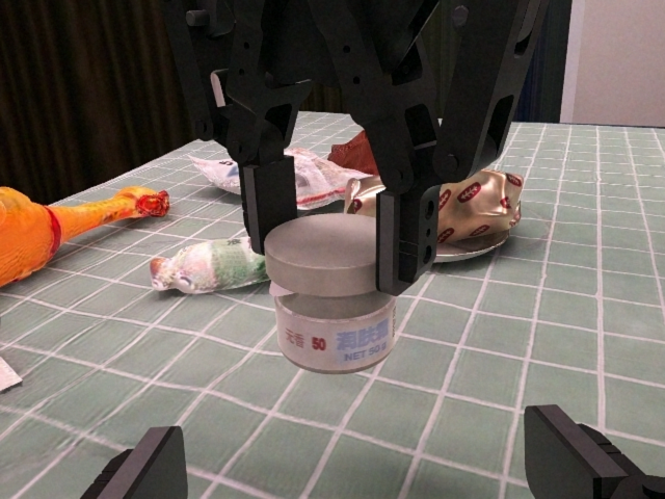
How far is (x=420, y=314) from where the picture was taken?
0.373 m

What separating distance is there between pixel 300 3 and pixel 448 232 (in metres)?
0.326

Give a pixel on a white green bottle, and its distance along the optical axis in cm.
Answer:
(211, 258), 39.7 cm

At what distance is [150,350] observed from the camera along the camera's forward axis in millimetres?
344

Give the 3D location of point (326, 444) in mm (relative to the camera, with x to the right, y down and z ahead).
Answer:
(-3, 92, 266)

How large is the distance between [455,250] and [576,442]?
0.358 metres

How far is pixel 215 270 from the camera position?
1.300 feet

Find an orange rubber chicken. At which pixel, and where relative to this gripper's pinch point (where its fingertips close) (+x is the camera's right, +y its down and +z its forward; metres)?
(56, 226), offset (-0.230, -0.069, 0.310)

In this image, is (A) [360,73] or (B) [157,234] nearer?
(A) [360,73]

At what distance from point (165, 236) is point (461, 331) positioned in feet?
0.972

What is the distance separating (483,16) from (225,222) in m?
0.434

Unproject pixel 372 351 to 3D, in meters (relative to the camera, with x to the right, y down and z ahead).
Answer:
(0.015, 0.038, 0.211)

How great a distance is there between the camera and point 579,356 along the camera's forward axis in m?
0.328

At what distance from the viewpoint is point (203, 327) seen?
0.361m

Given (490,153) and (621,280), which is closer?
(490,153)

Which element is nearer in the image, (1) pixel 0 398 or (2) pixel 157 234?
(1) pixel 0 398

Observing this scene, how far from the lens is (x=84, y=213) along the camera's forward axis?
493 millimetres

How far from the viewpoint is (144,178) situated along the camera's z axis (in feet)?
2.293

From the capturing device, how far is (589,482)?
0.104m
